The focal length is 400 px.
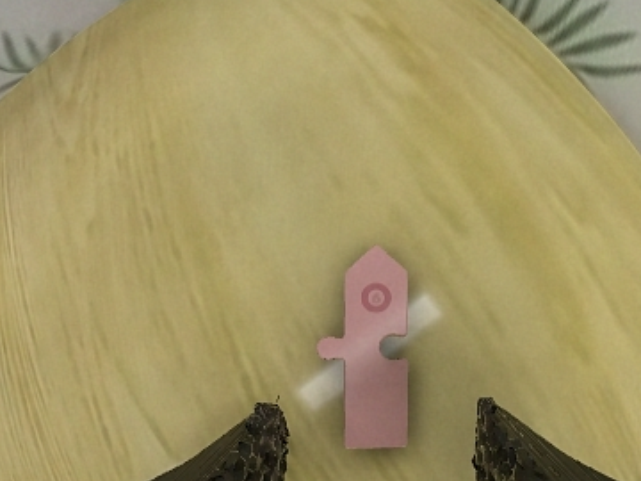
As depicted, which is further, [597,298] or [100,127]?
[100,127]

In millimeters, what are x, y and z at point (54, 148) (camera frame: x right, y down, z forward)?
(-158, -56, 196)

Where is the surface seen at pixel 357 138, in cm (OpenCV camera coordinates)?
(1.5, -4.3, 16.3)

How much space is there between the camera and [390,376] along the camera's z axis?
0.406ft

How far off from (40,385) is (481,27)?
0.282 m

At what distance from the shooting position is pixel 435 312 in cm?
13.4

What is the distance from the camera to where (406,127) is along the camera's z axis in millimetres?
161

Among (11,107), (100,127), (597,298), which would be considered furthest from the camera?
(11,107)

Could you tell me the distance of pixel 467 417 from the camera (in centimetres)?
12.0

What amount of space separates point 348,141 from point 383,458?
12.3 cm

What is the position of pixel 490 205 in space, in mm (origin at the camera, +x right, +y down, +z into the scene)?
(65, -14, 144)

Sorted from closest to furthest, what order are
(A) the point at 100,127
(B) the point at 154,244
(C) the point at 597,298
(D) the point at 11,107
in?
(C) the point at 597,298, (B) the point at 154,244, (A) the point at 100,127, (D) the point at 11,107

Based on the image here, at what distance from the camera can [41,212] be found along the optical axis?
182 millimetres

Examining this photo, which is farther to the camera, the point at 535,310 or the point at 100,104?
the point at 100,104

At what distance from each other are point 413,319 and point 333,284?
0.103ft

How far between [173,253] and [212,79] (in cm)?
9.2

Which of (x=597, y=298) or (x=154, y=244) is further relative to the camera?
(x=154, y=244)

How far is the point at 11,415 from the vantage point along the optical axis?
0.487 ft

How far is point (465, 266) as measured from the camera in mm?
138

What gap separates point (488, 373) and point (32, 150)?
10.66 inches

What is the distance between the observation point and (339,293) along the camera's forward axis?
142mm

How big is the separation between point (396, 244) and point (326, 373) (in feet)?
0.173

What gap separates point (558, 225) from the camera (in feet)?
0.449
